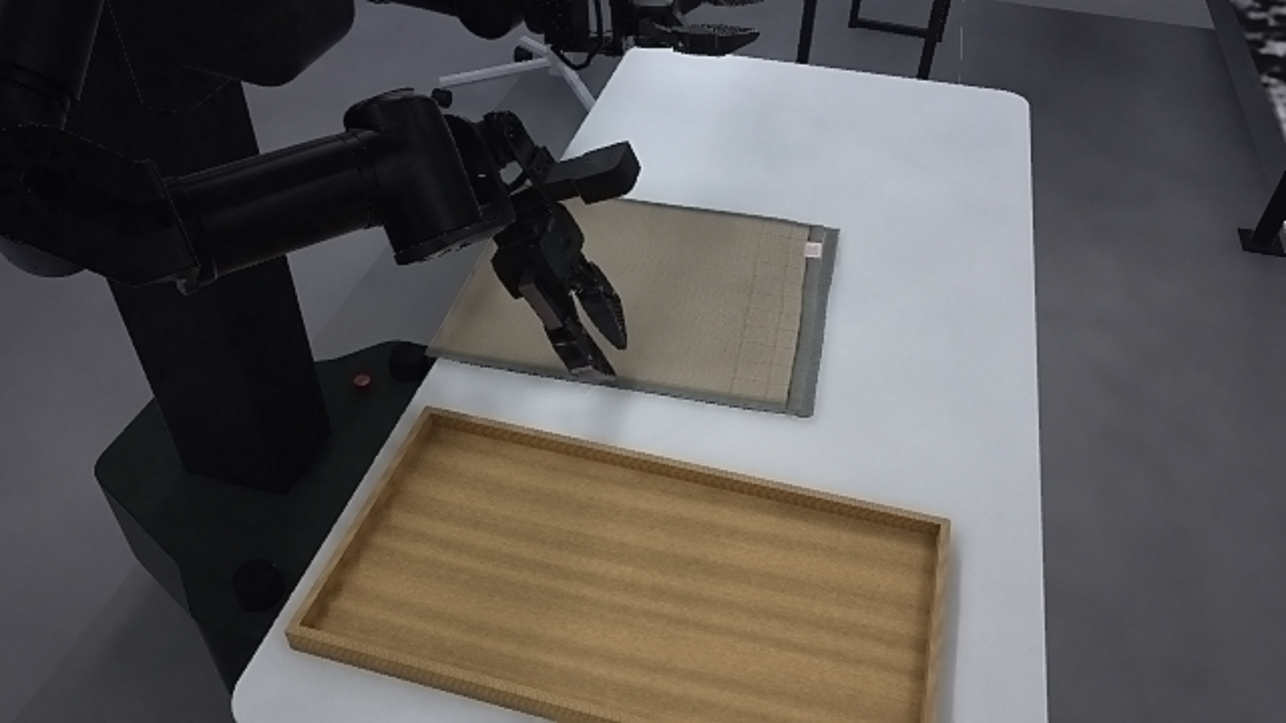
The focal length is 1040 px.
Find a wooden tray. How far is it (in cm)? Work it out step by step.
Position in the image: (891, 519)
Edge pixels: (430, 414), (940, 527)
Apparent span = √((940 - 430)² + (527 - 414)²) = 522 px
True span ≈ 47.4 cm
Depth = focal length · true span / apparent span = 1040 · 47.4 / 522 = 94.4 cm
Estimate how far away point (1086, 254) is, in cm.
261.3
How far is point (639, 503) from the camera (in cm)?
92.7
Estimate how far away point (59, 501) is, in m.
1.92
